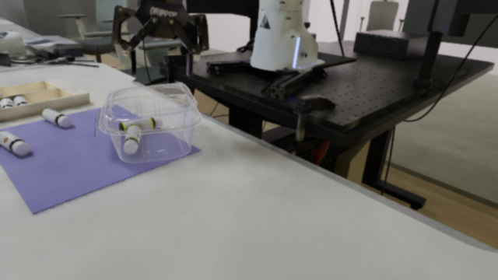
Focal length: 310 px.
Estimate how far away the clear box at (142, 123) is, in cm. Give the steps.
Physical size ≈ 17.2 cm
Opposite edges: (94, 129), (202, 117)
Size in pixels = sqrt((202 - 94)^2 + (129 - 117)^2) = 109 px
Depth = focal length * physical size / size in pixels = 310 * 17.2 / 109 = 48.9 cm
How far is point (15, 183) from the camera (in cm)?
43.9
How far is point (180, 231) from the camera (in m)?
0.368
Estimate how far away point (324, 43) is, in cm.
149.8
